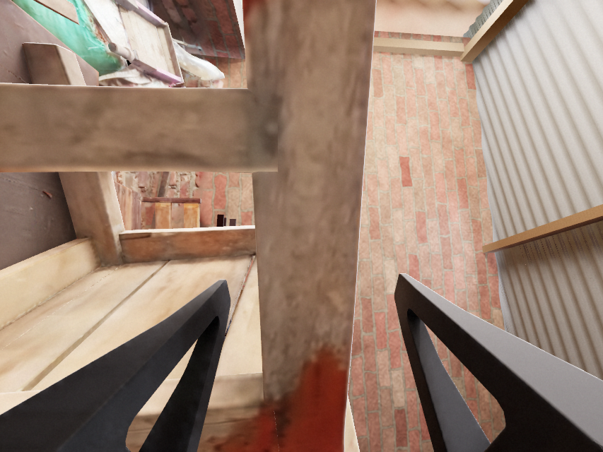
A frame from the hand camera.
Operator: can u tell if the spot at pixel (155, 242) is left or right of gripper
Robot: left
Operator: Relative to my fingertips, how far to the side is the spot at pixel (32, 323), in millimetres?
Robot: left 234 mm
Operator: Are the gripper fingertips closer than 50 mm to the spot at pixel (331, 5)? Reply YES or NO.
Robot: NO
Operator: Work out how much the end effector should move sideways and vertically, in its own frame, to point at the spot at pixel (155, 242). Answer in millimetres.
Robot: left 199 mm, then down 102 mm
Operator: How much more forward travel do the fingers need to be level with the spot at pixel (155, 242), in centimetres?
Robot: 19.5 cm
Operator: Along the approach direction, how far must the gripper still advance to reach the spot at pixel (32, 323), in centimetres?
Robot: 7.0 cm
